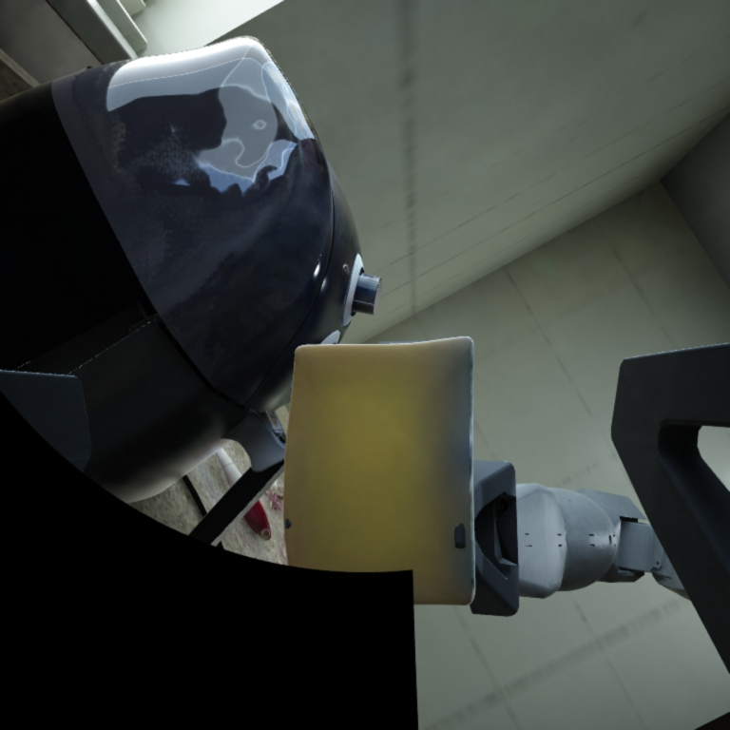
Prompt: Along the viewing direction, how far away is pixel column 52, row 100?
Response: approximately 35cm

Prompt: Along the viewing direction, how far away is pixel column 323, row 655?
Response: approximately 2cm

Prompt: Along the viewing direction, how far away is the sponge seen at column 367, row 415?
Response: approximately 21cm

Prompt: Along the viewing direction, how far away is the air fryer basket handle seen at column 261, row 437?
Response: approximately 43cm

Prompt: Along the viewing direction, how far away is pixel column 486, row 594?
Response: approximately 23cm

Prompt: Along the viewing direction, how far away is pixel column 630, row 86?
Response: approximately 129cm

